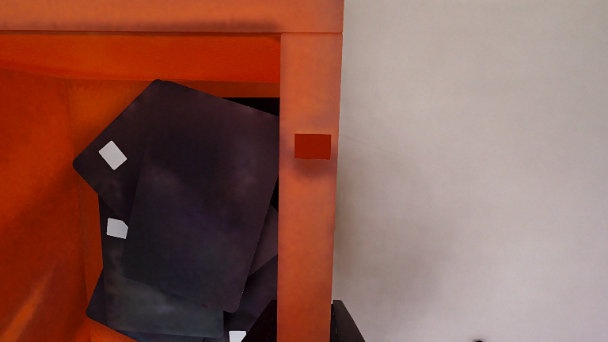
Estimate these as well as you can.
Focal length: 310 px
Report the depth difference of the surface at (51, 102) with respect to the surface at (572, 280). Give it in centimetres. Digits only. -3.3
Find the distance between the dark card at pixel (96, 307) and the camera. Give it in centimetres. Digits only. 14.3
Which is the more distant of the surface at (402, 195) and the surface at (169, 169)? surface at (402, 195)
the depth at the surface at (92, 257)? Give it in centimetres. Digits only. 14.6
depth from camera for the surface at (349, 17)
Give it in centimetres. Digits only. 14.2
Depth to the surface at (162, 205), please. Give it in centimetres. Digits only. 12.7
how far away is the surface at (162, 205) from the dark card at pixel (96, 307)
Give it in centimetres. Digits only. 6.4
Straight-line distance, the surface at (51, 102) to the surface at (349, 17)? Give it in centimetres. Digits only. 13.1
